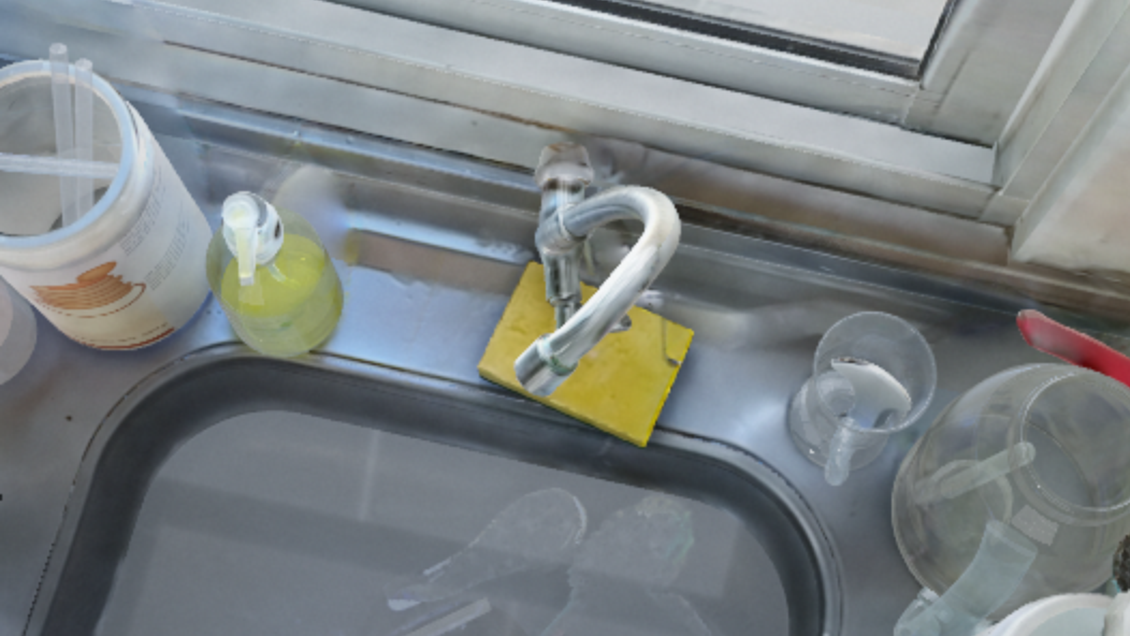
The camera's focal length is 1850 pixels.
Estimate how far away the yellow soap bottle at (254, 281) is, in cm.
96.4
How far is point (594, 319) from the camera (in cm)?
80.7
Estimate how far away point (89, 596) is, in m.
1.05
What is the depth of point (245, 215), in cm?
92.3
